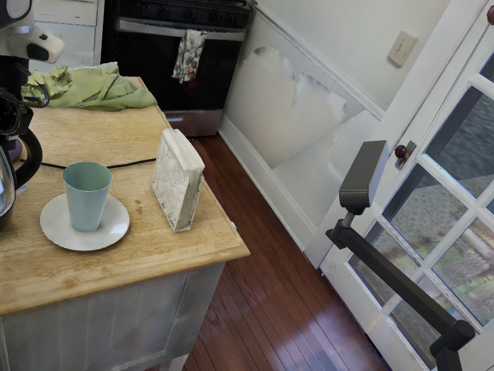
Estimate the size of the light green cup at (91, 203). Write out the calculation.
Physical size: about 14.1 cm
Endpoints: (85, 161), (96, 228)
Apparent size = sqrt((96 - 85)^2 + (228 - 161)^2) = 68 px
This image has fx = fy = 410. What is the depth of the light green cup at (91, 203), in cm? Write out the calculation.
Depth = focal length * physical size / apparent size = 410 * 14.1 / 68 = 85.0 cm
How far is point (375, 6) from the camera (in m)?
1.745
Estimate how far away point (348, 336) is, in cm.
196.3
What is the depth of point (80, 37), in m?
2.070
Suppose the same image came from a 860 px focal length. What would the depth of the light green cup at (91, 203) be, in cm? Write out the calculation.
Depth = focal length * physical size / apparent size = 860 * 14.1 / 68 = 178.3 cm
